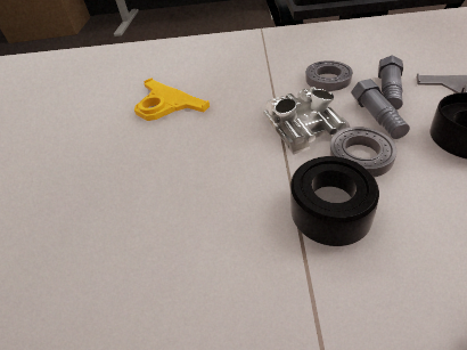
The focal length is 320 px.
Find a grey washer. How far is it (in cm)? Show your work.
Pixel: (339, 81)
Edge pixels: (305, 75), (351, 75)
Size in pixels = 351 - 305 = 46 px
Actual size ≈ 4.0 cm
Depth = focal length × actual size / size in pixels = 320 × 4.0 / 46 = 27.8 cm
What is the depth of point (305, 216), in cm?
15.8
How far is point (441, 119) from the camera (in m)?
0.202
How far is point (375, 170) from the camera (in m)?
0.193
